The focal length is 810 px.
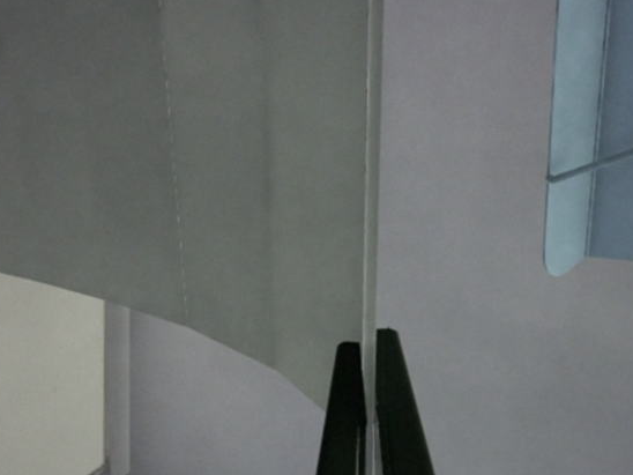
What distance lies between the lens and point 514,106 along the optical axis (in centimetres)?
68.5

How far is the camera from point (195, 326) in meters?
0.188

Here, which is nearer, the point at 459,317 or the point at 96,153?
the point at 96,153

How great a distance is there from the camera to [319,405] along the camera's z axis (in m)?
0.161

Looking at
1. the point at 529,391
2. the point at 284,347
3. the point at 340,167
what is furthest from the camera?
the point at 529,391

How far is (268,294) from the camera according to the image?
0.167 m

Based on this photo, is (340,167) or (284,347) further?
(284,347)

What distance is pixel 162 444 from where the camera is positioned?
0.899m

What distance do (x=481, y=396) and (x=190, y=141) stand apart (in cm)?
63.6

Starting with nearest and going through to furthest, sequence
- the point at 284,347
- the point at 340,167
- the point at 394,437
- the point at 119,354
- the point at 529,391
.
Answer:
the point at 394,437, the point at 340,167, the point at 284,347, the point at 529,391, the point at 119,354

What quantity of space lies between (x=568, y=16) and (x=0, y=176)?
0.630 feet

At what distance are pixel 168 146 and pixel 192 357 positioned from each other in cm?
70.9

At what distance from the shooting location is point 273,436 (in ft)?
2.773

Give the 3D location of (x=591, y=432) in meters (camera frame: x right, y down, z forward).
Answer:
(0.247, 0.175, 0.724)

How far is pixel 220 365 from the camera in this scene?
2.785 feet

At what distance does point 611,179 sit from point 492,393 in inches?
17.79

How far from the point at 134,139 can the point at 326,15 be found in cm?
6.5

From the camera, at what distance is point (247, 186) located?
0.527 feet

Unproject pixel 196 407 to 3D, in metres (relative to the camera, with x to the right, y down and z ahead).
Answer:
(-0.128, 0.181, 0.871)

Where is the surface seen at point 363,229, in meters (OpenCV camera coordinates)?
(0.008, -0.001, 0.134)

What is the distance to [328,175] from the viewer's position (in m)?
0.138

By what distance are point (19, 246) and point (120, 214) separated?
0.039 m

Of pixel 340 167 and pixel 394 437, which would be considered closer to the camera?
pixel 394 437
